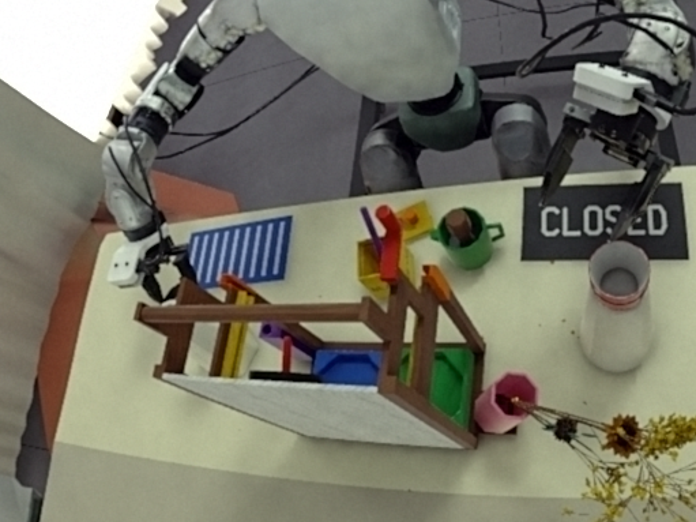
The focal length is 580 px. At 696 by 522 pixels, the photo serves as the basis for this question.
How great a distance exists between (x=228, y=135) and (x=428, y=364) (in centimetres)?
192.1

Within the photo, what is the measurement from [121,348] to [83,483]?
8.99 inches

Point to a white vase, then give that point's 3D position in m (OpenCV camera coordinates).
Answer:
(609, 341), at (0.252, 0.075, 0.522)

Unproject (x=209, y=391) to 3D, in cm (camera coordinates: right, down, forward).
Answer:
(-12.0, 11.3, 48.8)

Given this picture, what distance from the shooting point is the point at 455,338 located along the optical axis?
26.46 inches

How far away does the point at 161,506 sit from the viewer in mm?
733

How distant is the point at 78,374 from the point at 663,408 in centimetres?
87.6

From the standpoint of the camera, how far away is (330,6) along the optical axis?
619 mm

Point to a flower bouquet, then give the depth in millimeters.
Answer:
[617,436], 393 millimeters

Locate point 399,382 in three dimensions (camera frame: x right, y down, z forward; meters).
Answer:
(0.035, 0.082, 0.388)

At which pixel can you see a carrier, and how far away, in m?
[383, 404], 0.418 m

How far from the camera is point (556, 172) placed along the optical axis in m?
0.469

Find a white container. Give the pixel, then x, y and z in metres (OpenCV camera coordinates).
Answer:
[627,275], at (0.250, 0.011, 0.483)

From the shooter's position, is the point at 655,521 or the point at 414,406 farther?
the point at 655,521

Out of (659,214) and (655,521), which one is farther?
(659,214)

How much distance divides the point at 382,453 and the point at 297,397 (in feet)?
0.811

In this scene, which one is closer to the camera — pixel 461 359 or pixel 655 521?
pixel 655 521

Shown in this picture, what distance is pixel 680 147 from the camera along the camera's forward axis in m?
1.447

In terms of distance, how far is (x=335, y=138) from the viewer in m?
1.976

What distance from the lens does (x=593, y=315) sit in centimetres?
50.8

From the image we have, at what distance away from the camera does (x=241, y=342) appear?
0.560 meters
